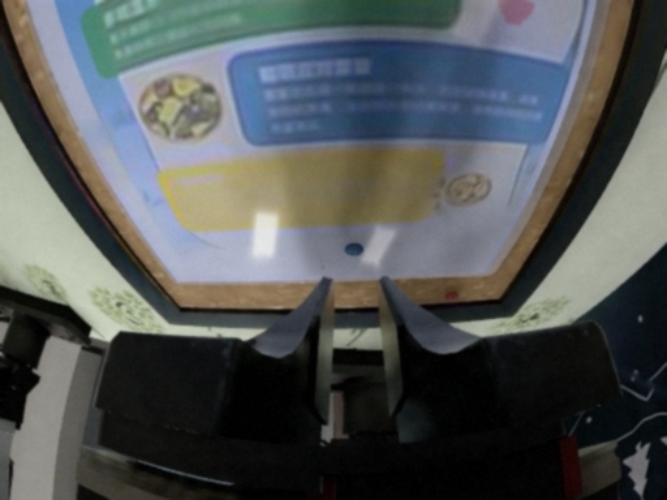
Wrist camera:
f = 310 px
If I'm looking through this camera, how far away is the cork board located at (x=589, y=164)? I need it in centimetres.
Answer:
10.4 cm
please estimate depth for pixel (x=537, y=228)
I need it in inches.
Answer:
5.7 in
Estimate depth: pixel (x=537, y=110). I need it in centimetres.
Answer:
9.1 cm
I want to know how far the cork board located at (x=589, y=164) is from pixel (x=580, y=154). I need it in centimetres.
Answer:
0.7 cm
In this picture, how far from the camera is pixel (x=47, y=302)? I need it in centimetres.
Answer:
26.2 cm
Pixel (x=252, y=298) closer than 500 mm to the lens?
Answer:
Yes
